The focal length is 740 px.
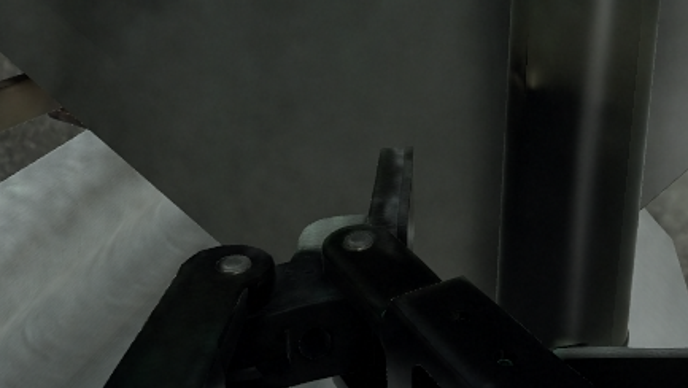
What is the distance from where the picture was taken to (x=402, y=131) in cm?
23.6

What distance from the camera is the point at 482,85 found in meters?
0.22

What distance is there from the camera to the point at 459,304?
9.5cm

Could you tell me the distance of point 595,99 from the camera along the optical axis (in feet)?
0.58

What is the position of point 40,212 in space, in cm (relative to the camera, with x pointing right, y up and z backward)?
(-16.3, -0.9, -43.1)

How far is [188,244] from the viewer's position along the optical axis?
0.61m

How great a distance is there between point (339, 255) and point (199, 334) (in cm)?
2.5

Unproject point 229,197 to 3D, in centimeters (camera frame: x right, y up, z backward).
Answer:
(-3.8, -0.1, -26.1)

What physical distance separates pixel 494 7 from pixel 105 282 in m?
0.39

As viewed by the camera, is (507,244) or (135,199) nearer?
(507,244)

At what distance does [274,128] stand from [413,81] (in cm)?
4.9

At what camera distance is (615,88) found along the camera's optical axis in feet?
0.58

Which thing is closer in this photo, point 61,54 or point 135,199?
point 61,54

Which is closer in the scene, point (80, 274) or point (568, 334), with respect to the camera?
point (568, 334)

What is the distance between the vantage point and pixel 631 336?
740mm

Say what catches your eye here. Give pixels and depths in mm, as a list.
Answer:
- black cylinder (558, 298): 199 mm

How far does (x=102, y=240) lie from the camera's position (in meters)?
0.49

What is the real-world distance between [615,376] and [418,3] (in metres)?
0.15
